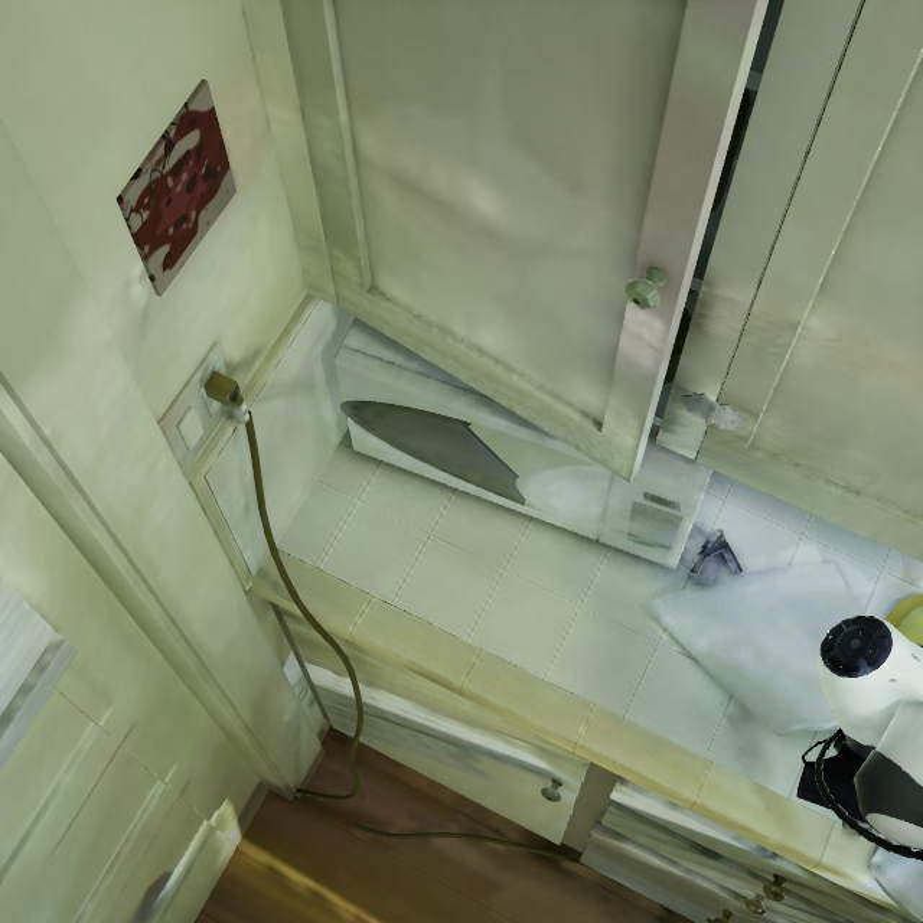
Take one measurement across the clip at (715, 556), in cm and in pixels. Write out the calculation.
True size: about 6.2 cm
Edges: (690, 569), (731, 549)
Apparent size = sqrt((731 - 690)^2 + (569 - 549)^2) = 46 px
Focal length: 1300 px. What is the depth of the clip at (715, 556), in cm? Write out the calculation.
Depth = focal length * true size / apparent size = 1300 * 6.2 / 46 = 175.2 cm
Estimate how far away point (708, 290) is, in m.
1.097
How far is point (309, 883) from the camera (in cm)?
241.1
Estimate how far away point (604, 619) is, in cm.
166.3
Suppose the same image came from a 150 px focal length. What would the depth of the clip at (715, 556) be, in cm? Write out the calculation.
Depth = focal length * true size / apparent size = 150 * 6.2 / 46 = 20.2 cm
